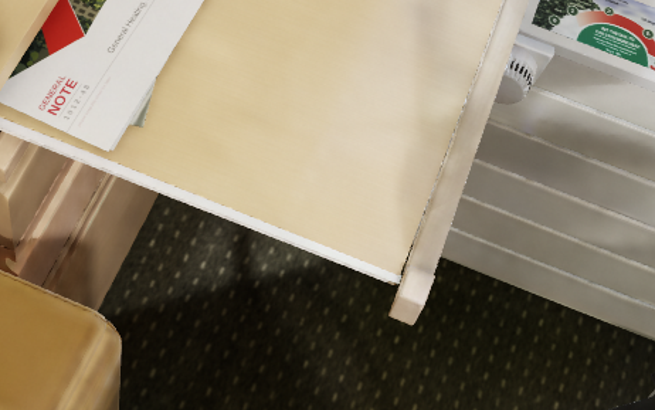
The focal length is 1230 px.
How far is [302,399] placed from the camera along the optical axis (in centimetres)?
158.4

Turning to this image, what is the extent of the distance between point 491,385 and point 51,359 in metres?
0.909

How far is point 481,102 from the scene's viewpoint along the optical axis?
99.2 cm

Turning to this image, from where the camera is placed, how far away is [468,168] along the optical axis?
959 mm

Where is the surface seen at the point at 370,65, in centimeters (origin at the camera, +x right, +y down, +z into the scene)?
(3.5, -11.2, 99.5)

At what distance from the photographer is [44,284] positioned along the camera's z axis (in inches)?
46.92

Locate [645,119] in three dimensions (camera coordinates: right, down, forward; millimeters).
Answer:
(307, -82, 1195)

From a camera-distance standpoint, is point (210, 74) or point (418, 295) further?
point (210, 74)

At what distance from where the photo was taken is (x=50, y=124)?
0.916 metres

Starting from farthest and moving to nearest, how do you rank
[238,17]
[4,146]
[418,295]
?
[238,17]
[4,146]
[418,295]

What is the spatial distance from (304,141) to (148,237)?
75.3 cm

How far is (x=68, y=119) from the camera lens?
0.920m

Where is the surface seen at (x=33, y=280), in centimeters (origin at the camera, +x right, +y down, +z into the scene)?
(-27.3, 7.0, 114.3)

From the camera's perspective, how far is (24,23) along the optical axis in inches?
36.19

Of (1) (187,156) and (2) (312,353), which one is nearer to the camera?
(1) (187,156)

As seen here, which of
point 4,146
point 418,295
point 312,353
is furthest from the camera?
point 312,353

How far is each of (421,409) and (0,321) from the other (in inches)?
33.86

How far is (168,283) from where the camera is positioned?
163.5cm

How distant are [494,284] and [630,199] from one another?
42.9 centimetres

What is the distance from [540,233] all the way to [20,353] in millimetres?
739

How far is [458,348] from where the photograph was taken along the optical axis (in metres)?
1.651

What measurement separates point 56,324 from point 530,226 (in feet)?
2.310

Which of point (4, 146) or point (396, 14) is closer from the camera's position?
point (4, 146)
